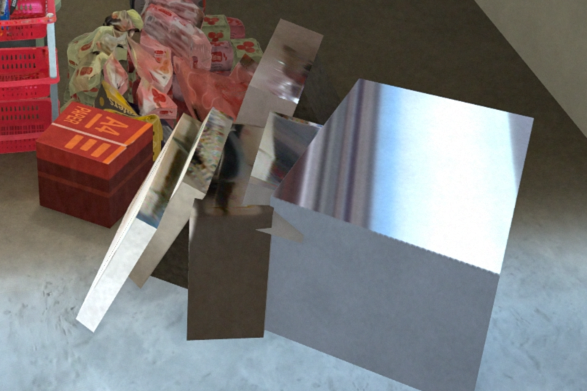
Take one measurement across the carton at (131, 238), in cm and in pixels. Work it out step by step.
True span ≈ 79.0 cm
Edge pixels: (87, 328), (192, 118)
Apparent span = √((192 − 87)² + (328 − 118)²) = 235 px
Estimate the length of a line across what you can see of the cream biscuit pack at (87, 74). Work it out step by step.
True span ≈ 17.1 cm
Edge pixels: (80, 90), (98, 51)
Apparent span = √((98 − 80)² + (90 − 51)²) = 43 px
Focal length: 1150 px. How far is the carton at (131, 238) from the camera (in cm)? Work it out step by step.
Distance from the camera = focal length × true span / apparent span = 1150 × 79.0 / 235 = 386.6 cm
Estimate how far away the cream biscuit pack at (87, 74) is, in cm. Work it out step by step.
Distance from the camera = focal length × true span / apparent span = 1150 × 17.1 / 43 = 457.3 cm
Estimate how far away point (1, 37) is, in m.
4.031
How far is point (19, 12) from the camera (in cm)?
423.5
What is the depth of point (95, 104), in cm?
442.6
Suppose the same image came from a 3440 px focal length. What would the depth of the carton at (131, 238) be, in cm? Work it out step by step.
Distance from the camera = focal length × true span / apparent span = 3440 × 79.0 / 235 = 1156.4 cm
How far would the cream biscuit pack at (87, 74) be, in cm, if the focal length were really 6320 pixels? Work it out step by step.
Distance from the camera = focal length × true span / apparent span = 6320 × 17.1 / 43 = 2513.3 cm
